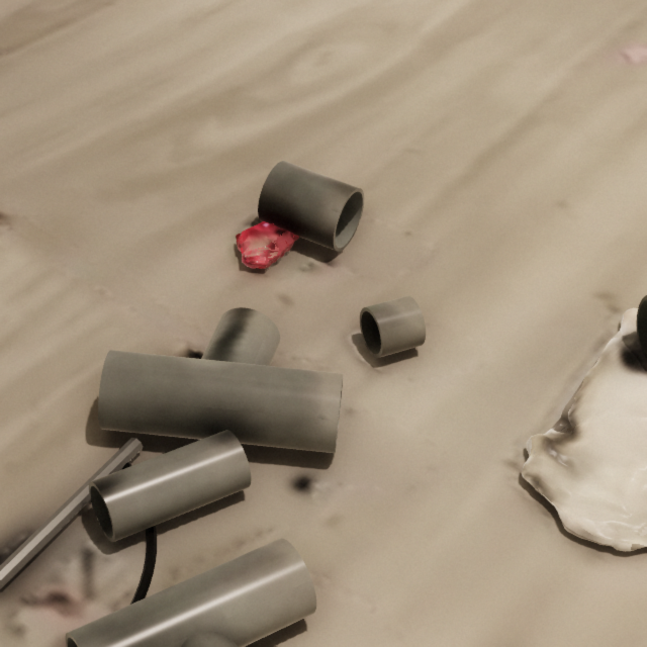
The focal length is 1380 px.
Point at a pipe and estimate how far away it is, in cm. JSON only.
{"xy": [207, 462], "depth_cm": 56.1}
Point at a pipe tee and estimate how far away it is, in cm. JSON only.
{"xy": [129, 398], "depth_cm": 58.1}
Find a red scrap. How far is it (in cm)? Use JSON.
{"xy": [256, 244], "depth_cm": 68.5}
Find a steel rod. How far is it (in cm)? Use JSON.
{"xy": [130, 445], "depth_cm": 59.0}
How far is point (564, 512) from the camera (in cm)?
57.5
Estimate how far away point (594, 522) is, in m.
0.570
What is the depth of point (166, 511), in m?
0.555
